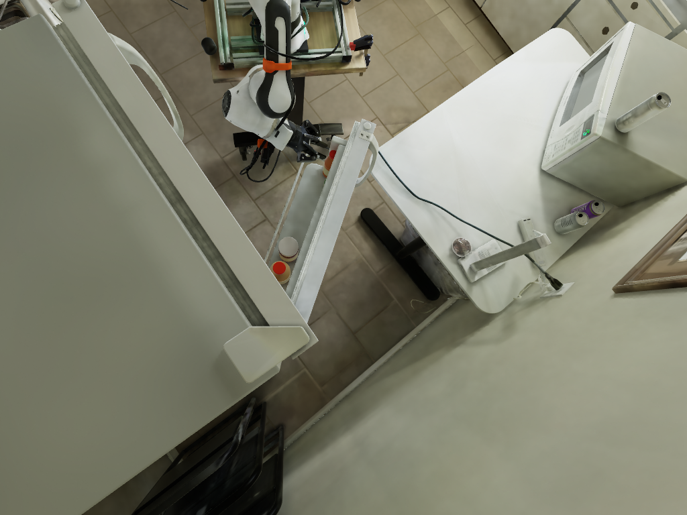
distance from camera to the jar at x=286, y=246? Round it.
about 125 cm

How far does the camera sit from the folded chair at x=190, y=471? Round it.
about 132 cm

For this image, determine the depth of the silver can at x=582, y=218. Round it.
about 148 cm

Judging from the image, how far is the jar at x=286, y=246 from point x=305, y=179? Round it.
about 31 cm

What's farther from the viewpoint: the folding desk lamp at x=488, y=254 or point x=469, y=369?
the folding desk lamp at x=488, y=254

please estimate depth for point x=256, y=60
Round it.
about 150 cm

